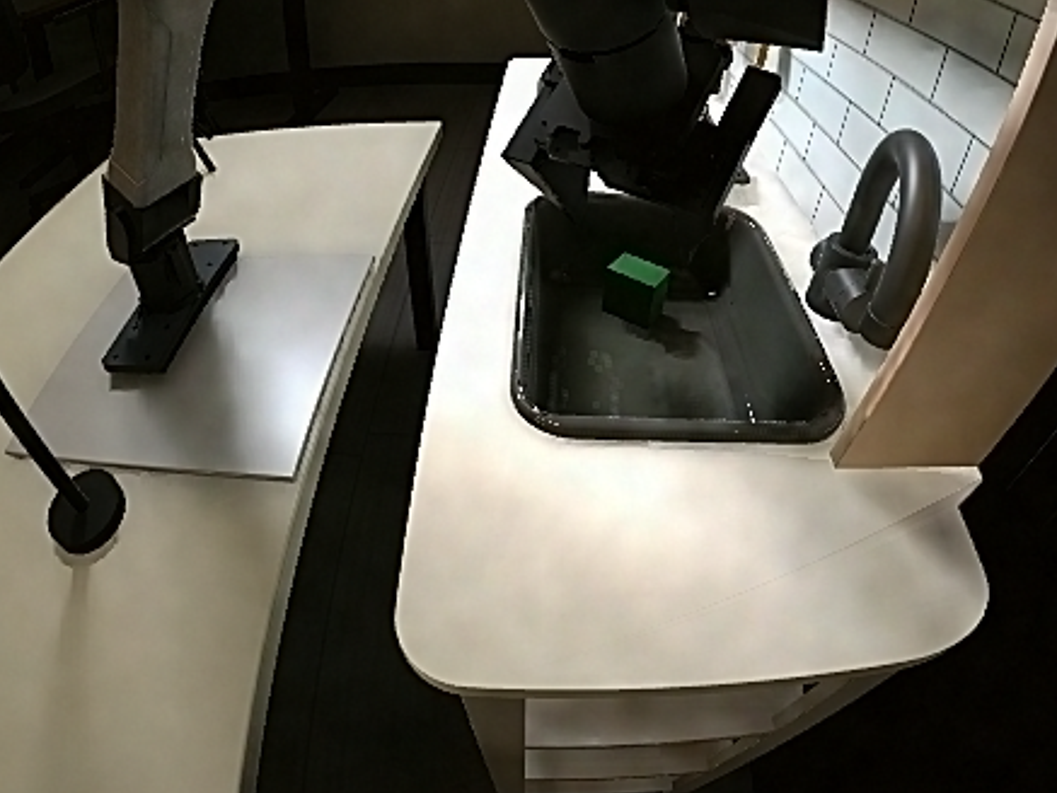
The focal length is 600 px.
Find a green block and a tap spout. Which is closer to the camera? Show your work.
Green block: at (622, 286), depth ≈ 41.6 cm
Tap spout: at (900, 291), depth ≈ 22.8 cm
Depths: 22.8 < 41.6
Answer: tap spout
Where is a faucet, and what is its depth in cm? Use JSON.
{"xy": [821, 288], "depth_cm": 35.3}
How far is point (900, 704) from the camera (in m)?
0.701
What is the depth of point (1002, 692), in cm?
70.5
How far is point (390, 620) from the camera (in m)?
0.751
